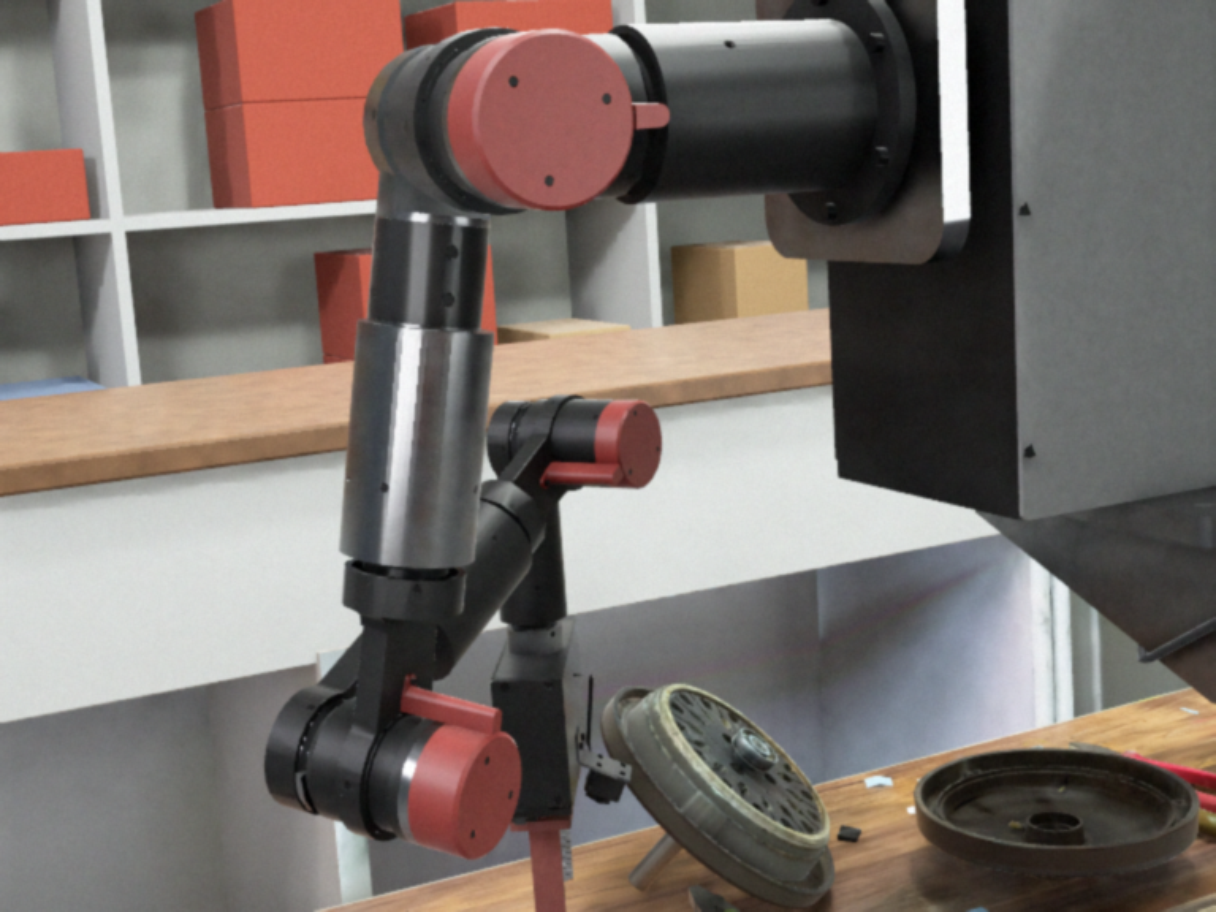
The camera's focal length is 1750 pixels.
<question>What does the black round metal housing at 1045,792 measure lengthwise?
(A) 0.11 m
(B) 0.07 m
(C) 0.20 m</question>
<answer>(C)</answer>
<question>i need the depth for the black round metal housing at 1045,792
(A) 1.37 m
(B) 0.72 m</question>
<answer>(A)</answer>
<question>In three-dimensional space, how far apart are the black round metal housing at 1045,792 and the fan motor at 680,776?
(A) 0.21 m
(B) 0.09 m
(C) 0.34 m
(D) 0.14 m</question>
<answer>(C)</answer>
